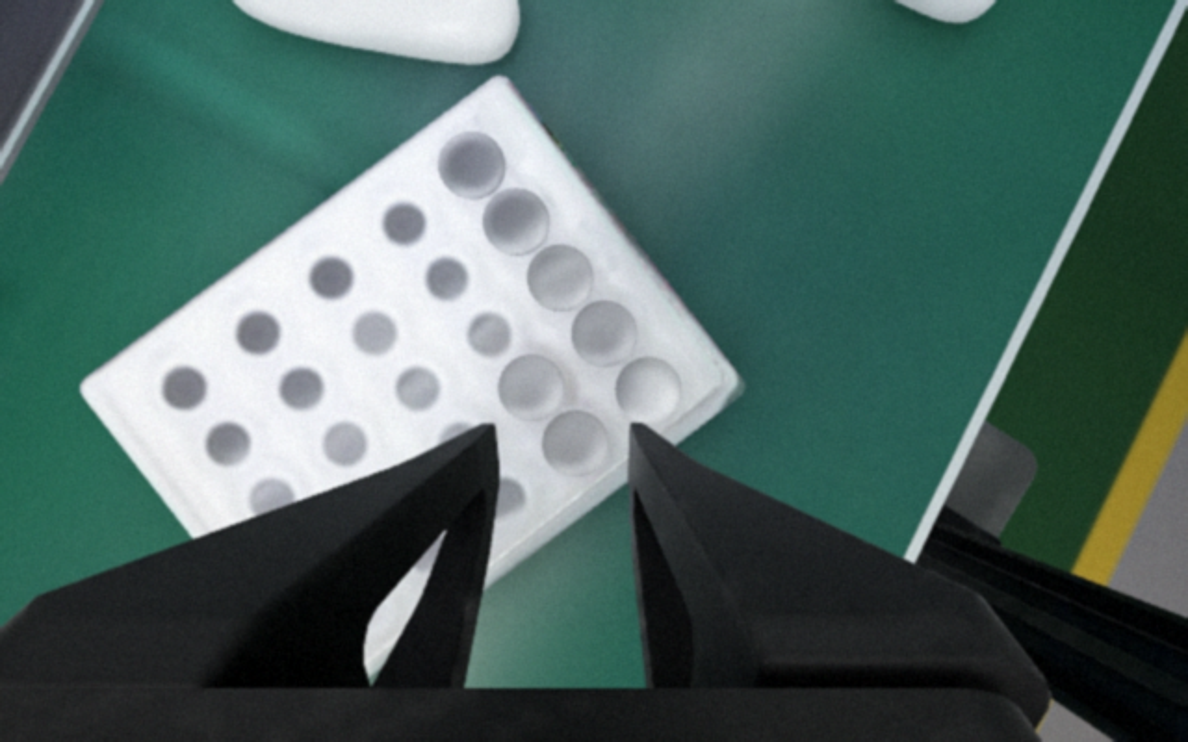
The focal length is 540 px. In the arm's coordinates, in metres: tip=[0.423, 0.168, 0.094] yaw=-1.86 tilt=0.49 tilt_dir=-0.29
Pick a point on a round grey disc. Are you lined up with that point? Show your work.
Round grey disc: at (574, 446)
Going straight down, the gripper lands at: (572, 432)
Offset right in the image ≈ 0.001 m
Offset up in the image ≈ -0.005 m
Image right, in the arm's axes = (cos(yaw), sin(yaw)) = (cos(-1.86), sin(-1.86)) = (-0.285, -0.958)
Image up, in the arm's axes = (-sin(yaw), cos(yaw)) = (0.958, -0.285)
Move = offset right × image right + offset up × image up = 0.001 × (-0.285, -0.958) + (-0.005) × (0.958, -0.285) = (-0.005, 0.000) m
Goal = tip + move = (0.423, 0.168) + (-0.005, 0.000) = (0.418, 0.168) m
Distance to move = √((-0.005)² + 0.000²) = 0.005 m
Lined up (within 0.02 m)? 0.005 < 0.02, so yes
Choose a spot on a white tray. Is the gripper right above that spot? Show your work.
White tray: at (268, 427)
Going straight down, the gripper lands at: (572, 432)
Offset right in the image ≈ -0.090 m
Offset up in the image ≈ 0.001 m
Image right, in the arm's axes = (cos(yaw), sin(yaw)) = (cos(-1.86), sin(-1.86)) = (-0.285, -0.958)
Image up, in the arm's axes = (-sin(yaw), cos(yaw)) = (0.958, -0.285)
Move = offset right × image right + offset up × image up = -0.090 × (-0.285, -0.958) + 0.001 × (0.958, -0.285) = (0.027, 0.086) m
Goal = tip + move = (0.423, 0.168) + (0.027, 0.086) = (0.450, 0.254) m
Distance to move = √(0.027² + 0.086²) = 0.090 m
Lined up (within 0.02 m)? 0.090 ≥ 0.02, so no
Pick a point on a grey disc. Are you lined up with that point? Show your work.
Grey disc: at (567, 279)
Going straight down, the gripper lands at: (572, 432)
Offset right in the image ≈ -0.001 m
Offset up in the image ≈ 0.046 m
Image right, in the arm's axes = (cos(yaw), sin(yaw)) = (cos(-1.86), sin(-1.86)) = (-0.285, -0.958)
Image up, in the arm's axes = (-sin(yaw), cos(yaw)) = (0.958, -0.285)
Move = offset right × image right + offset up × image up = -0.001 × (-0.285, -0.958) + 0.046 × (0.958, -0.285) = (0.044, -0.012) m
Goal = tip + move = (0.423, 0.168) + (0.044, -0.012) = (0.467, 0.156) m
Distance to move = √(0.044² + (-0.012)²) = 0.046 m
Lined up (within 0.02 m)? 0.046 ≥ 0.02, so no
